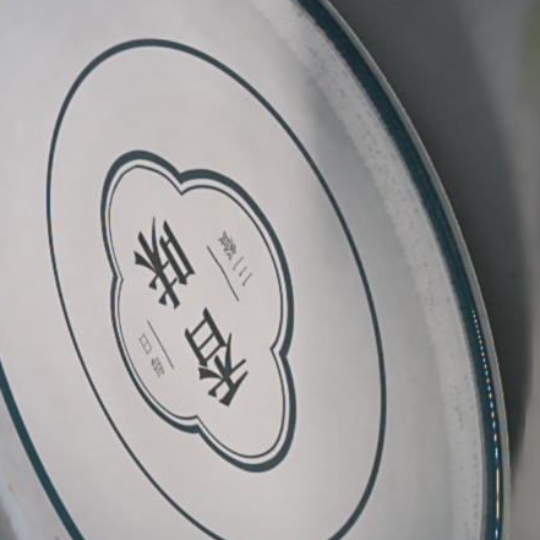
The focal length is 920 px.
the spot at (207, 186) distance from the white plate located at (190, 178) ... 0.6 cm.
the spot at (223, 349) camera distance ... 19.8 cm.
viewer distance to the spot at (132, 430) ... 24.0 cm.
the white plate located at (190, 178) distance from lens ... 19.0 cm.
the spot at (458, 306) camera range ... 12.6 cm.
